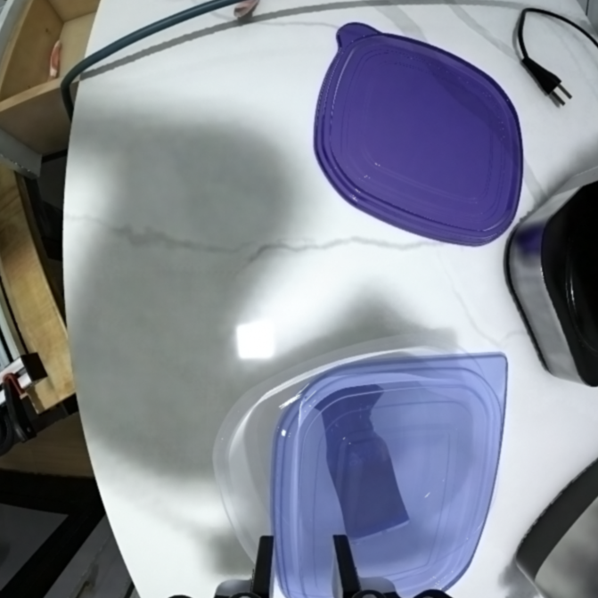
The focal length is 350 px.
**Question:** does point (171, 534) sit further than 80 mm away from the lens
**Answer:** Yep

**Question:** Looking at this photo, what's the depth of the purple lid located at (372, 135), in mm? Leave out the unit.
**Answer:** 218

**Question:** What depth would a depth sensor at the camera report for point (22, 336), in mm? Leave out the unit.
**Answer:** 365

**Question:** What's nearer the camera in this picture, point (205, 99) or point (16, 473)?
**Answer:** point (205, 99)

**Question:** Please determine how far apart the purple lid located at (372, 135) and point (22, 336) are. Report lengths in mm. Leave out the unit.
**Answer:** 481

